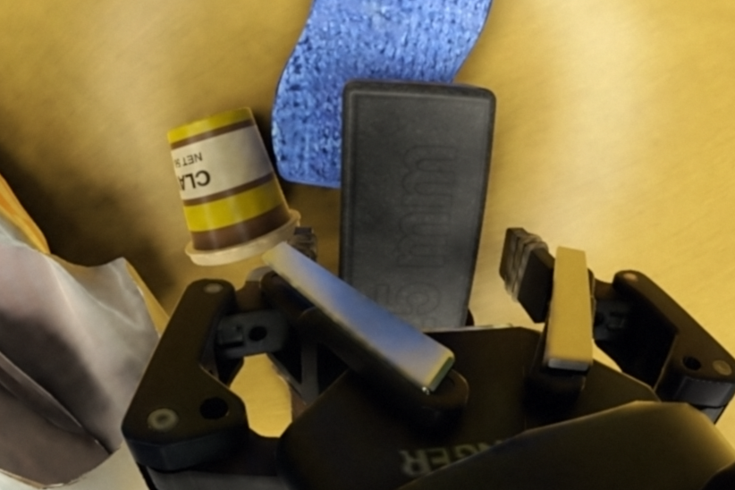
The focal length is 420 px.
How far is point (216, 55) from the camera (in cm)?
17.5
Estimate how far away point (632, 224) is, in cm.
17.5
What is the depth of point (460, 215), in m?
0.14
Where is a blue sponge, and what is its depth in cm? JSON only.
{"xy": [418, 12], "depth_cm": 13.7}
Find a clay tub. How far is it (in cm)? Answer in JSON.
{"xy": [225, 206], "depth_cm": 15.6}
